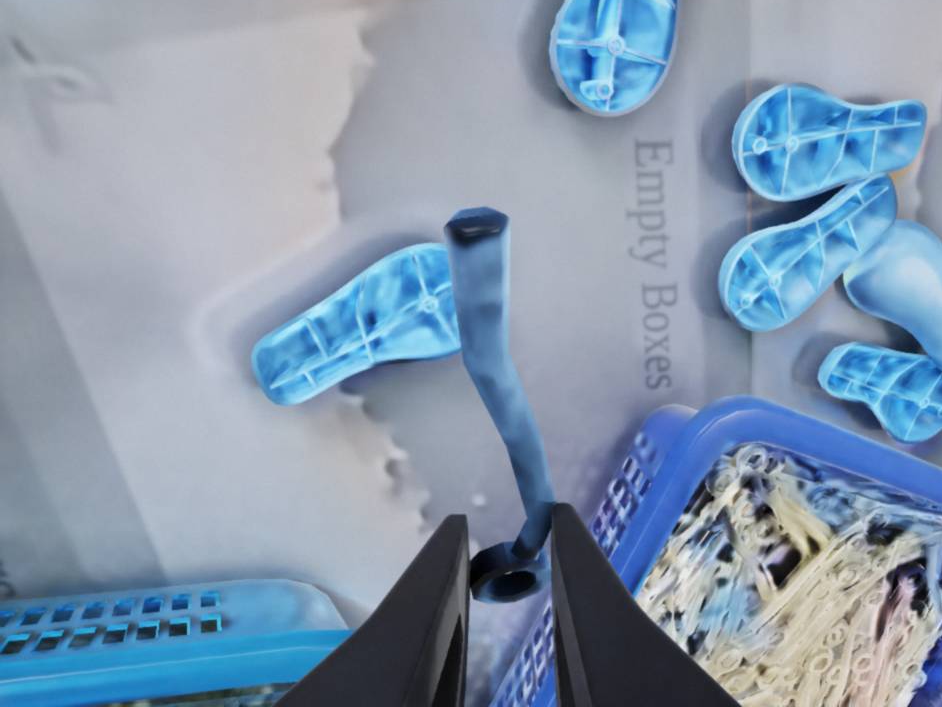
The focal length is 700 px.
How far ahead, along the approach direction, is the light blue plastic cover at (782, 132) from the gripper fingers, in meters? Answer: 0.149 m from the fingertips.
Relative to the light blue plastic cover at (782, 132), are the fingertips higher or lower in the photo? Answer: The fingertips are lower in the photo.
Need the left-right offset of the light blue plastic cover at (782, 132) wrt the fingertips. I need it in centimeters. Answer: Maybe 8.7 cm to the right.
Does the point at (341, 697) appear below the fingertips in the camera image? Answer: Yes.
